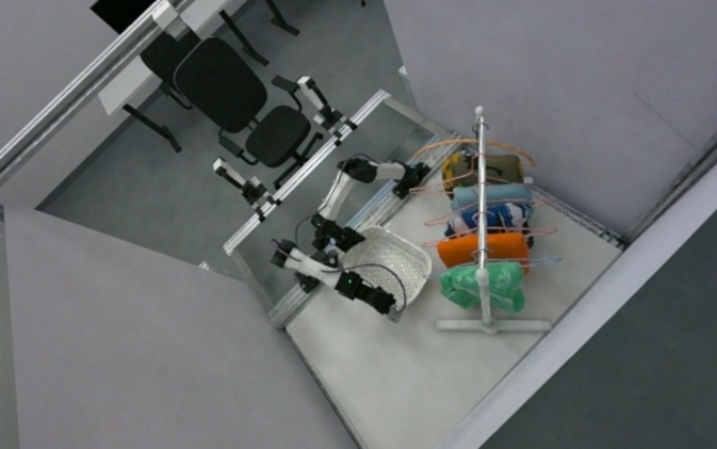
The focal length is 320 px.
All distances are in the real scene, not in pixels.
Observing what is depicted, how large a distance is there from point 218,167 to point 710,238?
8.107 ft

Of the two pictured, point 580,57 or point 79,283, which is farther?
point 79,283

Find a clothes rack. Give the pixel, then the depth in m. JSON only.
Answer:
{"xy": [487, 326], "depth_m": 1.100}

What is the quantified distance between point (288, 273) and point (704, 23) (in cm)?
147.6

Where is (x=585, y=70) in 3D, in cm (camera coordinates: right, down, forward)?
(54.7, -36.8, 75.9)

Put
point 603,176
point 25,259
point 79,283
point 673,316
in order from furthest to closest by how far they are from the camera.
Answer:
point 673,316, point 603,176, point 79,283, point 25,259

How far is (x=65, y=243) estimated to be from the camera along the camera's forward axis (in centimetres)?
87.0

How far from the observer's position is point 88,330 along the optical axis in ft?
2.358

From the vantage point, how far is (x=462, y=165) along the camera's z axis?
3.667 ft

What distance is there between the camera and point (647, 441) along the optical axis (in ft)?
4.584

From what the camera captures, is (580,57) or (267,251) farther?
(267,251)

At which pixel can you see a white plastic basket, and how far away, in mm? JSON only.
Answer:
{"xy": [403, 249], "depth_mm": 1351}

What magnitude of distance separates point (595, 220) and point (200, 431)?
1.421m

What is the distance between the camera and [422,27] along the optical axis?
3.582 feet

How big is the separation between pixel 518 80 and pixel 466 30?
21.6 centimetres

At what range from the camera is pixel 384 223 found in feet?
4.829

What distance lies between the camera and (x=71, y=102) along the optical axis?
78.2 cm

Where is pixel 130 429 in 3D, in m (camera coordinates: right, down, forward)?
(-0.438, 0.394, 0.619)

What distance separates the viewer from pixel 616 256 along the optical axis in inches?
42.00
